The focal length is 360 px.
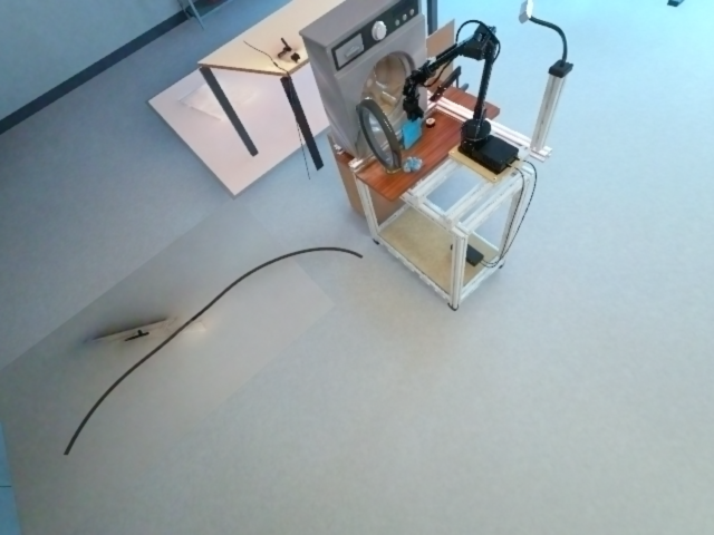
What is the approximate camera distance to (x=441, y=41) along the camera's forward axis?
1.56m

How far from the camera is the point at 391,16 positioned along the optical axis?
1.10m

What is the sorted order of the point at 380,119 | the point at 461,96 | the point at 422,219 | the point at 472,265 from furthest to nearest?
the point at 422,219 → the point at 472,265 → the point at 461,96 → the point at 380,119

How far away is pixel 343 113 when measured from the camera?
122.9cm

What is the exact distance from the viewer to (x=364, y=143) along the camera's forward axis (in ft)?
4.43

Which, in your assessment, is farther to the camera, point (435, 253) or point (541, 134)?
point (435, 253)

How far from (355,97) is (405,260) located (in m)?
0.92

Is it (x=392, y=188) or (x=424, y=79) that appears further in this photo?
(x=392, y=188)

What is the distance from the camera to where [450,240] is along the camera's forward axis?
1.89 metres

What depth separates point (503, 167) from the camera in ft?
3.92

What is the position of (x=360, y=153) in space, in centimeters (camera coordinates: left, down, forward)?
(-1.5, -43.9, 137.3)

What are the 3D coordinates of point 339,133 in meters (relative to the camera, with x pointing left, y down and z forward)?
(0.066, -0.513, 1.365)

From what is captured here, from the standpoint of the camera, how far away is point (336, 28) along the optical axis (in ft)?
3.46

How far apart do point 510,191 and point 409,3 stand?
68.6 centimetres

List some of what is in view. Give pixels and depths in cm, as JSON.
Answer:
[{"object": "blue folded cloth", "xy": [409, 127], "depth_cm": 135.4}, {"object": "grey washing machine soap drawer", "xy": [357, 45], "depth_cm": 108.6}, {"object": "grey washing machine door", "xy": [373, 127], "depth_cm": 120.2}]

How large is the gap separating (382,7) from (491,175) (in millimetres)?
622

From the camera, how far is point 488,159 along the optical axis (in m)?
1.20

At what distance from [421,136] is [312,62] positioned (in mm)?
515
